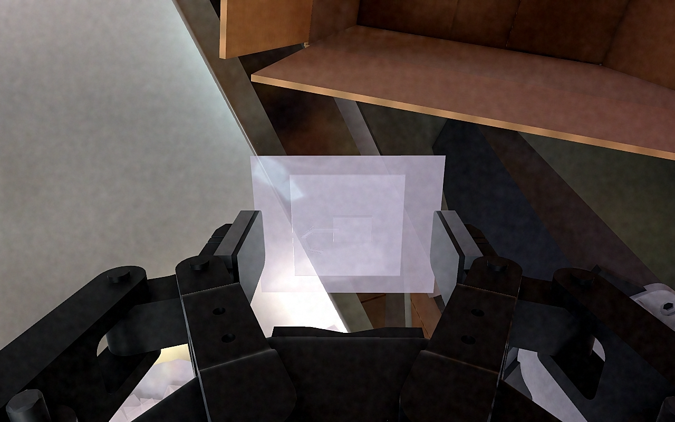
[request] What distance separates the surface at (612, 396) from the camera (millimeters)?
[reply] 86 mm, roughly.
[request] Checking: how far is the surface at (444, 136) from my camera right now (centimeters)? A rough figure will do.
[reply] Somewhere near 107 cm.
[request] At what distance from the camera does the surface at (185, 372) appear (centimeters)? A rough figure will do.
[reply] Looks like 49 cm.
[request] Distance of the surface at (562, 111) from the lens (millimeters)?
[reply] About 231 mm.
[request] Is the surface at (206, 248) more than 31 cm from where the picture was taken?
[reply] nope
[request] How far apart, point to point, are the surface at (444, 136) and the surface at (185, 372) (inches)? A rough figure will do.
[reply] They're about 32 in apart.
